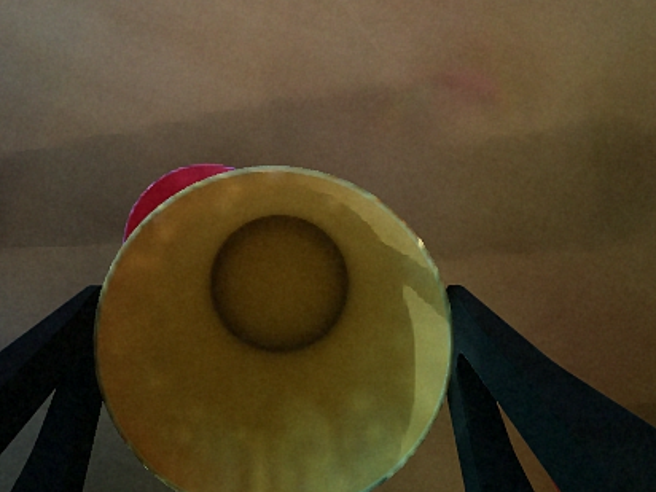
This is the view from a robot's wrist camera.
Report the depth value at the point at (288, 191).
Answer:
Close to 13.2 centimetres.
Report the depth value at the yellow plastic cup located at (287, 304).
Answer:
Close to 19.2 centimetres.
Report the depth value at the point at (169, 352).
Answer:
Close to 14.4 centimetres.
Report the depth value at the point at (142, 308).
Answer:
Close to 12.9 centimetres.
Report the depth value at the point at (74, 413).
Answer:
Close to 10.2 centimetres.
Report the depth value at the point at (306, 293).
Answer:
Close to 19.3 centimetres.
